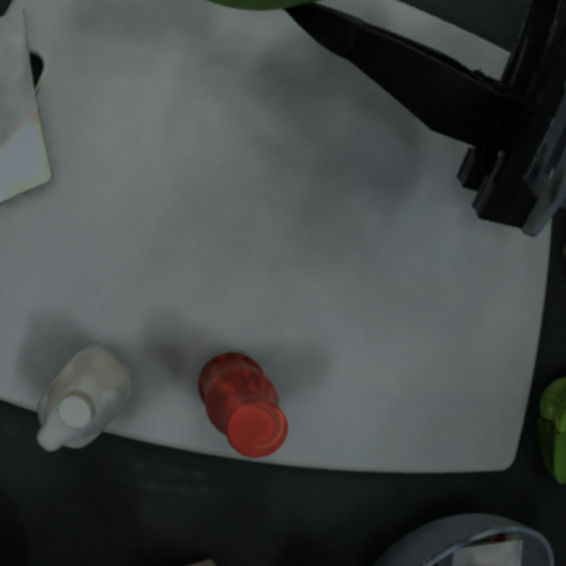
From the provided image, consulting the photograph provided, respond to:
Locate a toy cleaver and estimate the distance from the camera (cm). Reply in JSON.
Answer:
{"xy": [0, 57], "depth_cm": 18.6}

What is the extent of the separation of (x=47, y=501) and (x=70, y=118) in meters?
0.196

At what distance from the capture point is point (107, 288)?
203 mm

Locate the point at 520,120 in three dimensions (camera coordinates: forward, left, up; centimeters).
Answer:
(13.6, -8.3, 5.3)

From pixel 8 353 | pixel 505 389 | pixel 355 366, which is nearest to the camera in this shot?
pixel 8 353

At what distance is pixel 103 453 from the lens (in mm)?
207

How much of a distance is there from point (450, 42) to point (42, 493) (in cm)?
35.2

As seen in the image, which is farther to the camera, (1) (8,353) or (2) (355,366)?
(2) (355,366)

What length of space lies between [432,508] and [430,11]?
0.316 meters

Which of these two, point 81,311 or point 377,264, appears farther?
point 377,264

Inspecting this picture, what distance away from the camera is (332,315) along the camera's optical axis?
0.227 meters

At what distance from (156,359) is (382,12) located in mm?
234

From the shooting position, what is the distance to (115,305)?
0.667 ft

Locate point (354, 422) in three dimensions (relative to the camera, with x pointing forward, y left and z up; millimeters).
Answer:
(229, -36, -73)

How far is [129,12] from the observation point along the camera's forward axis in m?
0.204

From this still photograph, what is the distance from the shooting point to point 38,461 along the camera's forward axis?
0.652ft

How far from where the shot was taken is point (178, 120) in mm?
210

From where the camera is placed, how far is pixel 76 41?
7.78 inches
